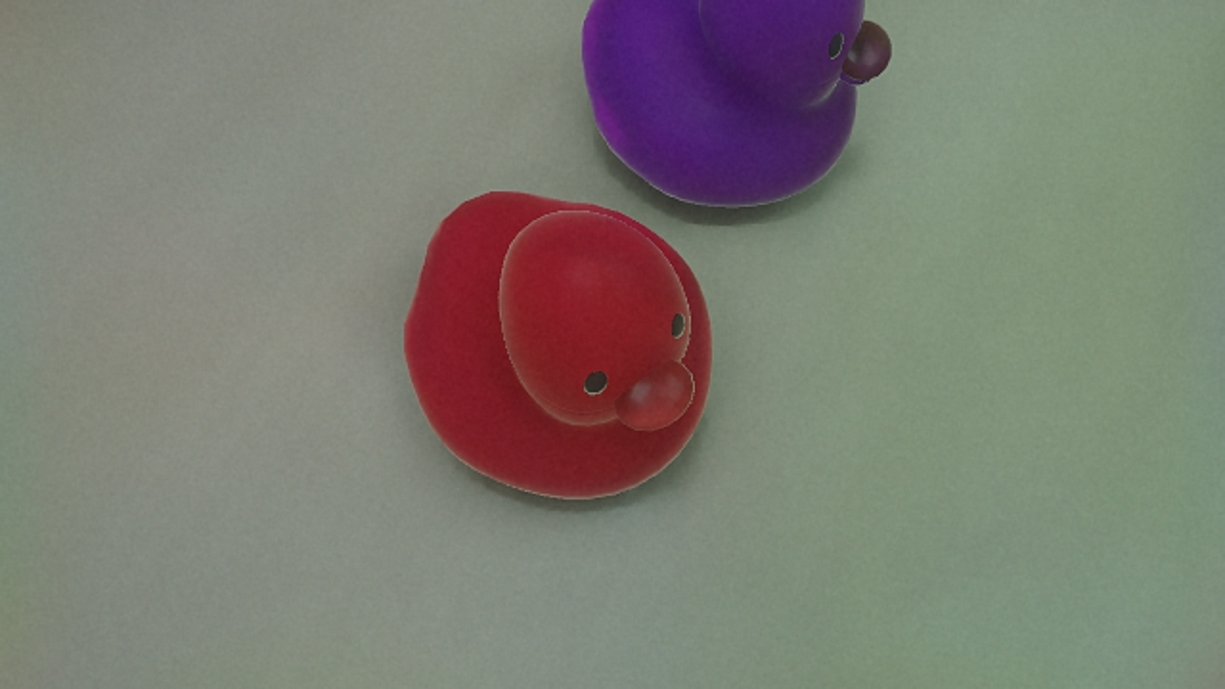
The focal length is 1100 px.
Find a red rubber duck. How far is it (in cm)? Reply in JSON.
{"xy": [512, 320], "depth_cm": 14.8}
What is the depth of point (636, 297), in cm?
14.3
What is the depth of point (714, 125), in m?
0.191
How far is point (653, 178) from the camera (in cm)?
19.9
